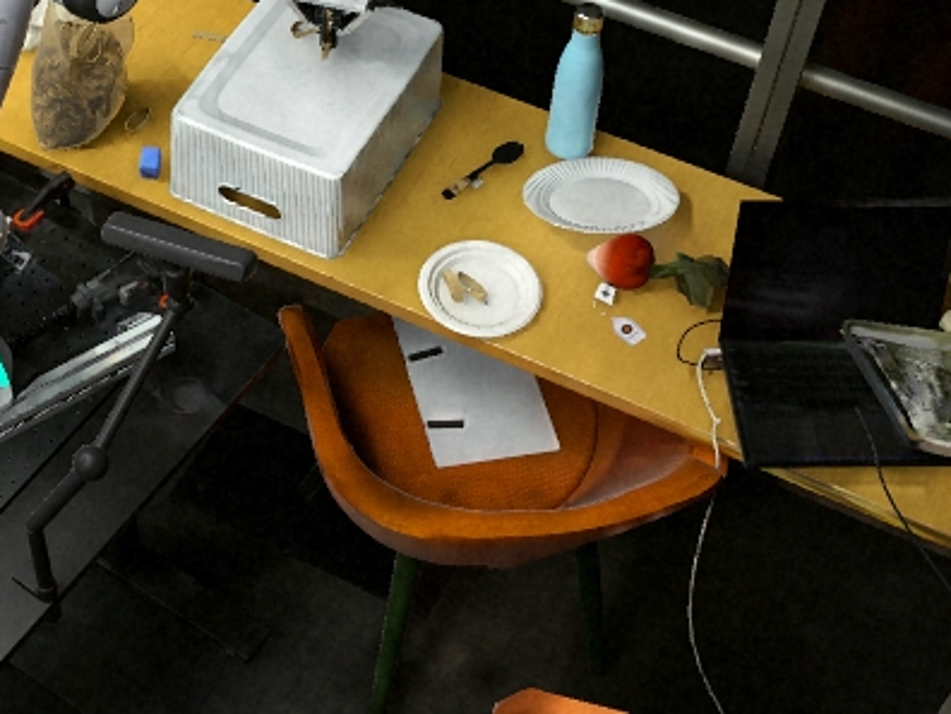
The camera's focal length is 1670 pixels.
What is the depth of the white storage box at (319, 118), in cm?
244.3
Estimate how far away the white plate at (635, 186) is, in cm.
240.9
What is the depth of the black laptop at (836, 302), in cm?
219.1
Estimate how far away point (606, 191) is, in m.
2.468
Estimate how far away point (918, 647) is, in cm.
285.3
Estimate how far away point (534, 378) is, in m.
2.598
